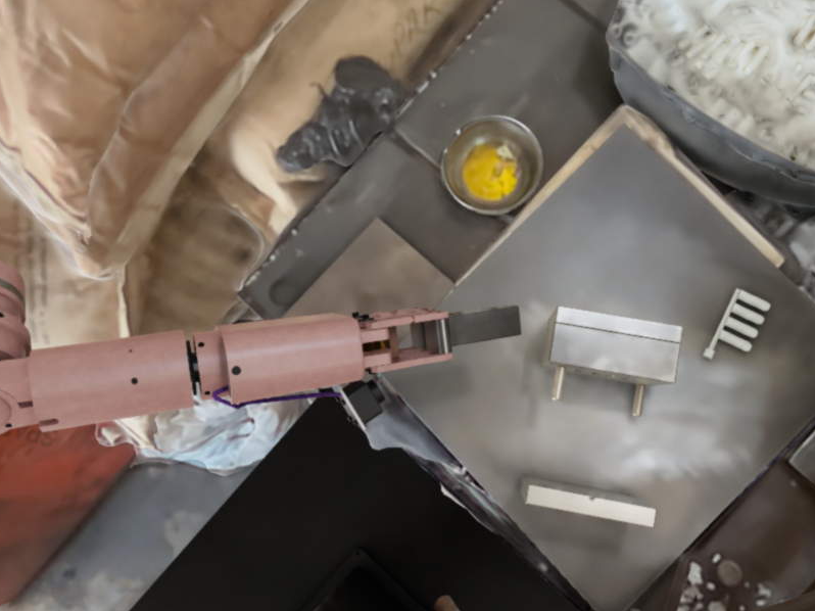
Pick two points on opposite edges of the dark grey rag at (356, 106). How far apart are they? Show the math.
True span: about 10.6 cm
Edges: (327, 159), (378, 69)
Span in the image = sqrt((378 - 327)^2 + (159 - 69)^2) = 103 px
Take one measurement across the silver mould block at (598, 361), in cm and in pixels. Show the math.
True span: about 10.2 cm
Edges: (543, 352), (676, 374)
Span in the image = sqrt((676 - 543)^2 + (374 - 352)^2) = 135 px
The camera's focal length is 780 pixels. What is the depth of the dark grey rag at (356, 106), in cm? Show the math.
Distance from the camera = focal length * true span / span in the image = 780 * 10.6 / 103 = 80.3 cm
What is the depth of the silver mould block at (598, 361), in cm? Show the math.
Distance from the camera = focal length * true span / span in the image = 780 * 10.2 / 135 = 58.9 cm
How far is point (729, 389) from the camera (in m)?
0.677
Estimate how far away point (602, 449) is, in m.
0.677
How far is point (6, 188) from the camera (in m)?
0.729
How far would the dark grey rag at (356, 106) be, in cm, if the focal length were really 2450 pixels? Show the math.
Distance from the camera = focal length * true span / span in the image = 2450 * 10.6 / 103 = 252.1 cm
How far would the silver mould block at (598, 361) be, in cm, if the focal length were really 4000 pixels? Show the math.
Distance from the camera = focal length * true span / span in the image = 4000 * 10.2 / 135 = 302.2 cm
